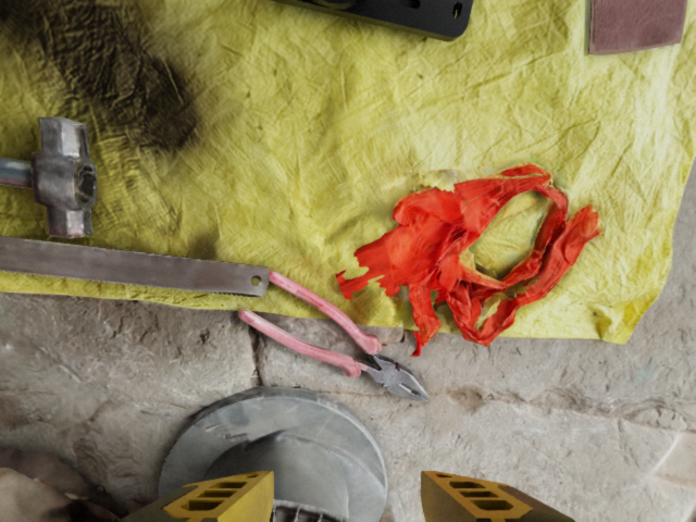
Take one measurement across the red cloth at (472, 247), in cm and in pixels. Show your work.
Actual size ≈ 16.7 cm
Opposite edges: (412, 314), (544, 169)
Size in the image = √((544 - 412)² + (314 - 169)²) = 196 px
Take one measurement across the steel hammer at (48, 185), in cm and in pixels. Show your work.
Actual size ≈ 8.5 cm
Opposite edges: (48, 117), (48, 233)
Size in the image = 233 - 117 = 116 px
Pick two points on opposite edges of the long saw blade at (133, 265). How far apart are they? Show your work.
Actual size ≈ 2.9 cm
Opposite edges: (131, 283), (135, 251)
Size in the image = √((135 - 131)² + (283 - 251)²) = 32 px
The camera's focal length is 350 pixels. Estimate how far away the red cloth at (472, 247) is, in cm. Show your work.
Distance from the camera = focal length · actual size / size in the image = 350 · 16.7 / 196 = 29.8 cm
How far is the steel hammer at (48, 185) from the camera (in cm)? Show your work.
Distance from the camera = focal length · actual size / size in the image = 350 · 8.5 / 116 = 25.6 cm
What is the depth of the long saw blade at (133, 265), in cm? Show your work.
Distance from the camera = focal length · actual size / size in the image = 350 · 2.9 / 32 = 31.7 cm
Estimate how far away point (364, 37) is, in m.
0.26
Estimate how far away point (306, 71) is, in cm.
26.9
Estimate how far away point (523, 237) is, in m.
0.33
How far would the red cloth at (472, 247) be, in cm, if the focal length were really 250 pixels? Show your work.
Distance from the camera = focal length · actual size / size in the image = 250 · 16.7 / 196 = 21.3 cm
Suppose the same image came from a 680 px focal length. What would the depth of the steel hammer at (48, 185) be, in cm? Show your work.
Distance from the camera = focal length · actual size / size in the image = 680 · 8.5 / 116 = 49.8 cm
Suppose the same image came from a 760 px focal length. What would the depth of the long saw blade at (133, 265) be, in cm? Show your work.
Distance from the camera = focal length · actual size / size in the image = 760 · 2.9 / 32 = 68.9 cm
